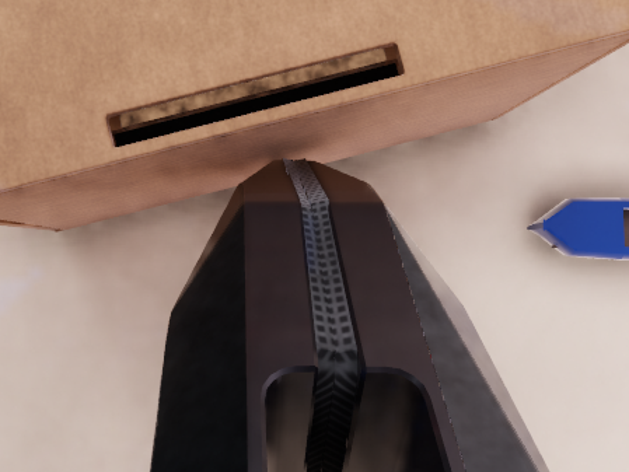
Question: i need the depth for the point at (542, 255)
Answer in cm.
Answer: 13.7 cm

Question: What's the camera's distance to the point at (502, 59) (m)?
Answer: 0.078 m

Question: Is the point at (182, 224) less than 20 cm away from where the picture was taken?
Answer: Yes

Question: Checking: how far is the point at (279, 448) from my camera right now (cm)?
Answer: 6.5 cm

